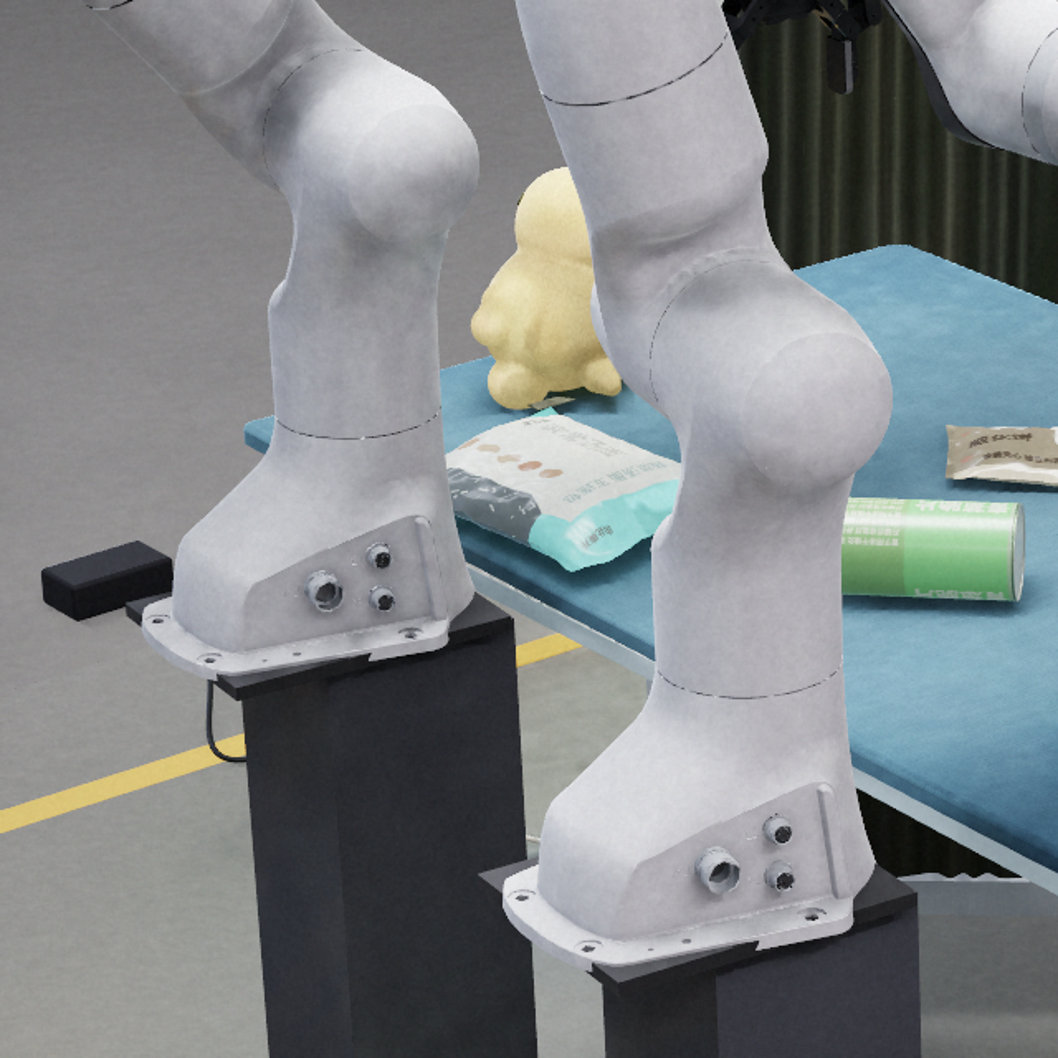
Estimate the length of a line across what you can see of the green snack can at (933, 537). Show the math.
Real size ≈ 6.5 cm
Edge pixels: (931, 598), (935, 500)
Apparent size = √((935 - 931)² + (598 - 500)²) = 98 px
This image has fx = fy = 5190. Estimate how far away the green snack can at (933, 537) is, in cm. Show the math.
Depth = focal length × real size / apparent size = 5190 × 6.5 / 98 = 344.2 cm
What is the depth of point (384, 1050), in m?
3.53
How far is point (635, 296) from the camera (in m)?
2.95
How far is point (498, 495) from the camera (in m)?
3.58
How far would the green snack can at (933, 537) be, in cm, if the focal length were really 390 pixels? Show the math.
Depth = focal length × real size / apparent size = 390 × 6.5 / 98 = 25.9 cm
